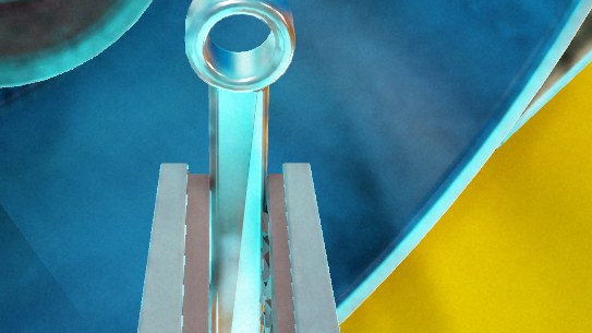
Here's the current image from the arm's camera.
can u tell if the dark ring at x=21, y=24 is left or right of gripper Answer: left
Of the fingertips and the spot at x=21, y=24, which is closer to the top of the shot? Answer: the spot at x=21, y=24
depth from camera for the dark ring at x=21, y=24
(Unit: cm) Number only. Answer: 18.7
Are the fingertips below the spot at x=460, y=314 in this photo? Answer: no
